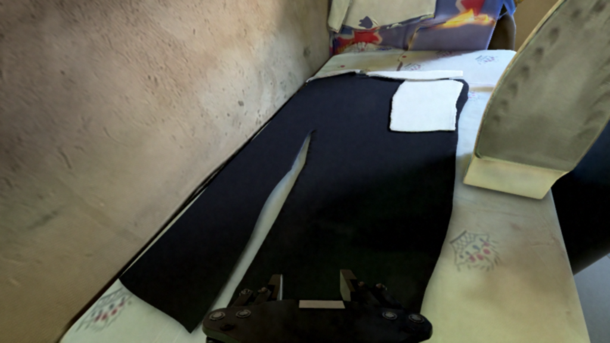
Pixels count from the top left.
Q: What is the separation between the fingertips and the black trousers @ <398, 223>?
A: roughly 198 mm
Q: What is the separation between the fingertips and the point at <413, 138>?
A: roughly 364 mm
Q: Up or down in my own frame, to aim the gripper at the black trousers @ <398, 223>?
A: up
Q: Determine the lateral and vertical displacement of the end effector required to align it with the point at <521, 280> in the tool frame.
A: 230 mm right, then 31 mm down
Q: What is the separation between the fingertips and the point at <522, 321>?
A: roughly 228 mm
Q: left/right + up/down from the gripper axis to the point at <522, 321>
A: 208 mm right, then 62 mm down
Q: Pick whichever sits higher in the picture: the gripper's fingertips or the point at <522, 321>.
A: the gripper's fingertips
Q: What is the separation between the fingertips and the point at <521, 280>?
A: roughly 250 mm
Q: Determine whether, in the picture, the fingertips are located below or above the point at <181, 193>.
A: below
